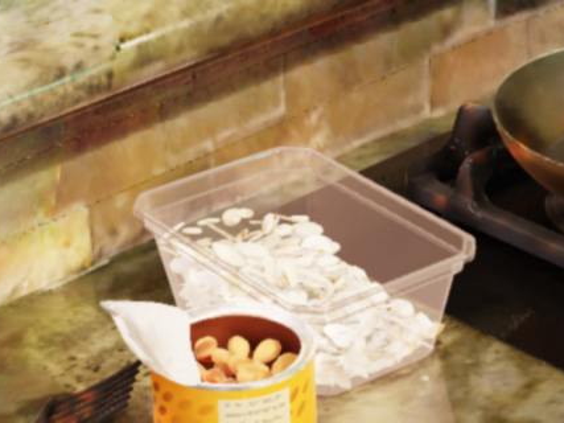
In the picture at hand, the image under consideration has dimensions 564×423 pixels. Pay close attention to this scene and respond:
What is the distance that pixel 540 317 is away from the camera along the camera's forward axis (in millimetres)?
1241

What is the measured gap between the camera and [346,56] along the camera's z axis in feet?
4.66

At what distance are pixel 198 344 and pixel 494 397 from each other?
0.17 m

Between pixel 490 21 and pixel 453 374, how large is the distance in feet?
1.29

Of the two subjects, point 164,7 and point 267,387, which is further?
point 164,7

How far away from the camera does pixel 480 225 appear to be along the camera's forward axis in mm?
1306

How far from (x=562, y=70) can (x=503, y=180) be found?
0.312 ft

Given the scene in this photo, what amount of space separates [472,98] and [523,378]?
376 millimetres

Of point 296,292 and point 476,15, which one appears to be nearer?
point 296,292

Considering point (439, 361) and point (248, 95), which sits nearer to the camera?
point (439, 361)

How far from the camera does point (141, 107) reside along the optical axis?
130.8cm

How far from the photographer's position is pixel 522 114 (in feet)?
4.28

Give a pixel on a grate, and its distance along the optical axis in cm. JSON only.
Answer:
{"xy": [478, 155], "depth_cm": 130.7}

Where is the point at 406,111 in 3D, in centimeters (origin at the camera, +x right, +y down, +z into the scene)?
(8.5, -6.8, 148.0)

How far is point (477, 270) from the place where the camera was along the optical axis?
4.242 feet

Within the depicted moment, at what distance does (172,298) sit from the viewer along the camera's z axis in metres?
1.28

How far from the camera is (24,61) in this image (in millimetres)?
1174

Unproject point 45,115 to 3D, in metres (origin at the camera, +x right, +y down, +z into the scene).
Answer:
(-0.129, -0.052, 1.182)
